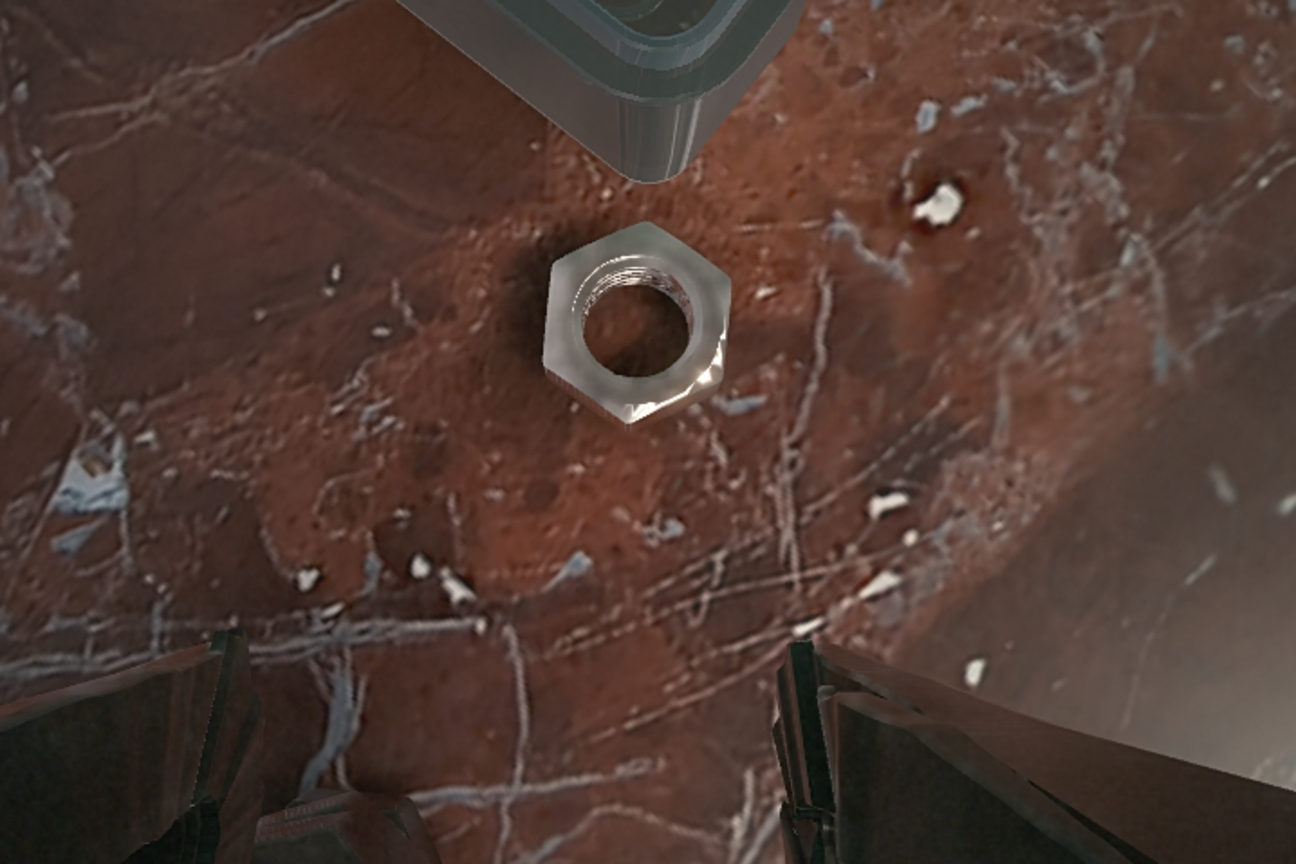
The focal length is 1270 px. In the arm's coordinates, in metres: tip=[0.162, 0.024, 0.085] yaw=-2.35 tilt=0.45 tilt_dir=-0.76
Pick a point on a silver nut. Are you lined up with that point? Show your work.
Silver nut: at (620, 260)
Where the gripper would land: (566, 674)
Error right in the picture ≈ 0.007 m
Error up in the picture ≈ 0.054 m
Picture right, in the arm's axes = (cos(yaw), sin(yaw)) = (cos(-2.35), sin(-2.35)) = (-0.703, -0.711)
Picture up, in the arm's axes = (-sin(yaw), cos(yaw)) = (0.711, -0.703)
Move = error right * picture right + error up * picture up = 0.007 * (-0.703, -0.711) + 0.054 * (0.711, -0.703) = (0.033, -0.043) m
Goal = tip + move = (0.162, 0.024) + (0.033, -0.043) = (0.195, -0.019) m
Distance to move = sqrt(0.033^2 + (-0.043)^2) = 0.054 m
Lined up (within 0.02 m)? 0.054 >= 0.02, so no
